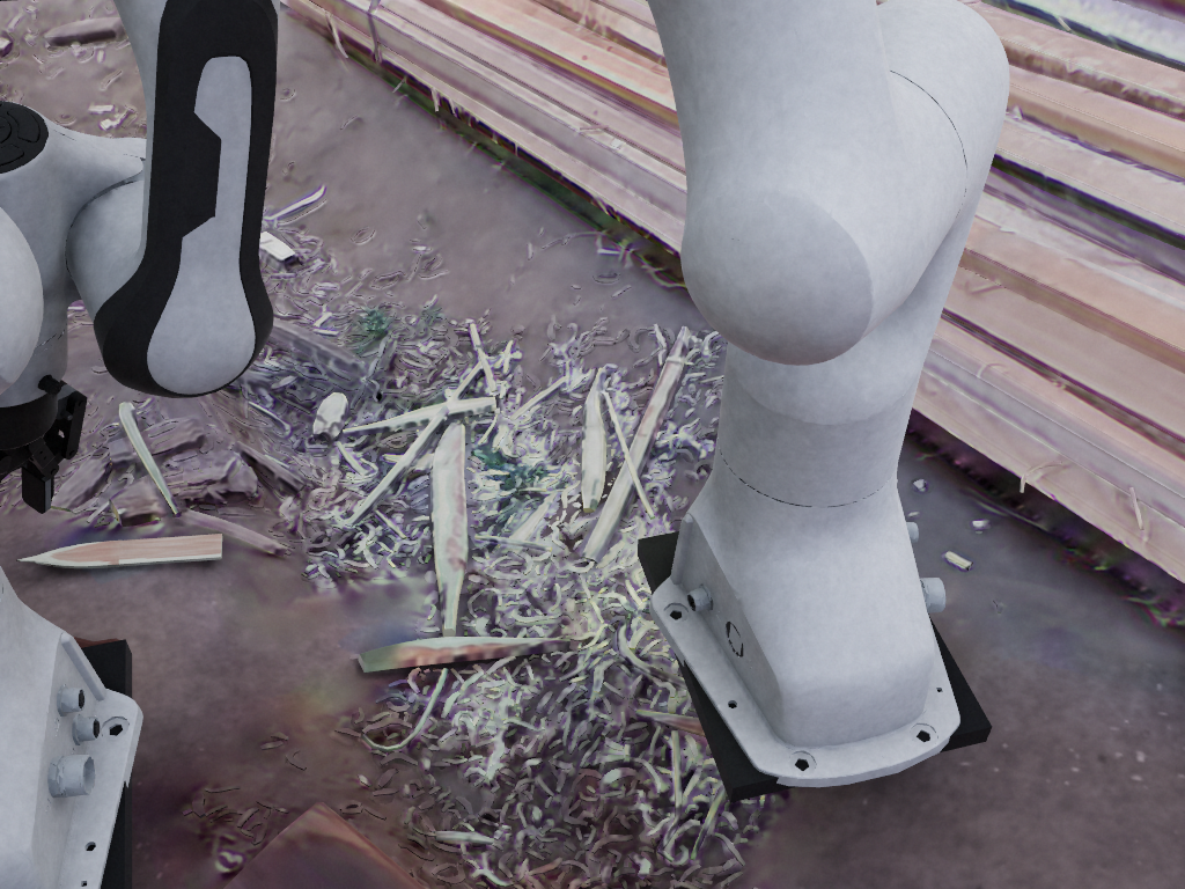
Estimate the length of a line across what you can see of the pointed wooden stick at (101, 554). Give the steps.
Physical span: about 15.1 cm
Endpoints: (16, 561), (221, 546)
Apparent span = sqrt((221 - 16)^2 + (561 - 546)^2) = 206 px
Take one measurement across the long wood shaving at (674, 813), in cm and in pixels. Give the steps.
Physical span: about 9.5 cm
Endpoints: (672, 861), (679, 735)
Apparent span = sqrt((679 - 672)^2 + (861 - 735)^2) = 126 px
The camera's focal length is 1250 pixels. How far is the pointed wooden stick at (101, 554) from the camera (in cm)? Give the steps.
Depth = focal length * physical span / apparent span = 1250 * 15.1 / 206 = 91.6 cm
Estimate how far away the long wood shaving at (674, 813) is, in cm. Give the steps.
Depth = focal length * physical span / apparent span = 1250 * 9.5 / 126 = 94.2 cm
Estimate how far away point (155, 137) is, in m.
0.646
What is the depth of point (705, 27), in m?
0.549
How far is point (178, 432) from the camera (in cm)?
106.5
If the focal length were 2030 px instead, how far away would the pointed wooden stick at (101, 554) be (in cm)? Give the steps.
Depth = focal length * physical span / apparent span = 2030 * 15.1 / 206 = 148.8 cm
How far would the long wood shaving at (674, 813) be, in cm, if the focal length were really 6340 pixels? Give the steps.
Depth = focal length * physical span / apparent span = 6340 * 9.5 / 126 = 478.0 cm
